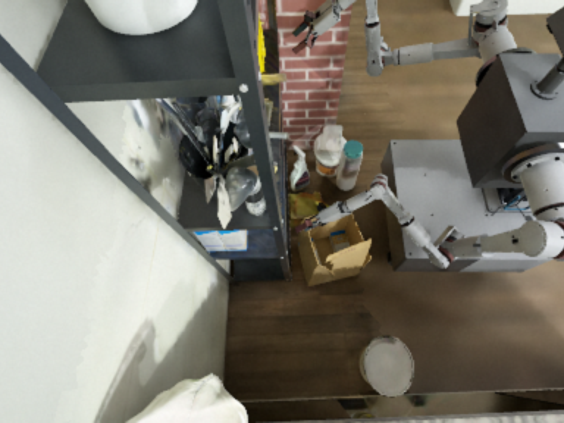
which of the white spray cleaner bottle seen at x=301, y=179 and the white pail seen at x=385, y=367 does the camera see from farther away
The white spray cleaner bottle
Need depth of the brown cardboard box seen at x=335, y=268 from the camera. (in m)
1.36 m
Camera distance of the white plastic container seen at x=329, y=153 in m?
1.62 m
